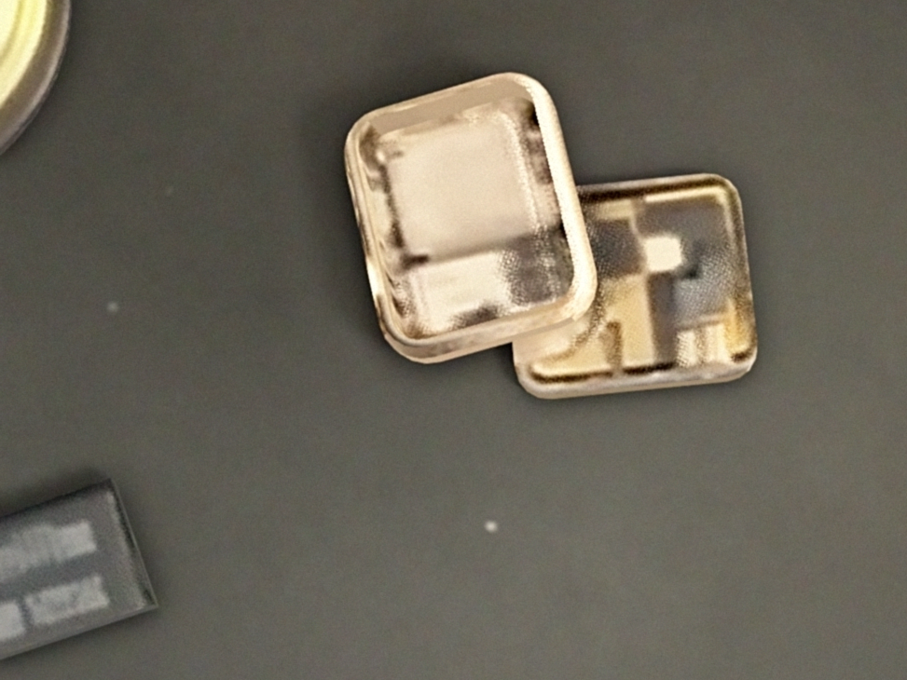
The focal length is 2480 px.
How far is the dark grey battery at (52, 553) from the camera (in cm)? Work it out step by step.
Physical span ≈ 2.0 cm
Endpoints: (36, 504), (79, 633)
Apparent span = √((79 − 36)² + (633 − 504)²) = 136 px
Depth = focal length × physical span / apparent span = 2480 × 2.0 / 136 = 36.5 cm
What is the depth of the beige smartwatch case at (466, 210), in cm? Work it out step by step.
Physical span ≈ 4.0 cm
Endpoints: (437, 92), (499, 344)
Apparent span = √((499 − 437)² + (344 − 92)²) = 260 px
Depth = focal length × physical span / apparent span = 2480 × 4.0 / 260 = 38.2 cm
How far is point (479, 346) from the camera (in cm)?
36.6
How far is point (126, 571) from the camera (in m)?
0.36
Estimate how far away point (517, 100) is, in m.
0.38
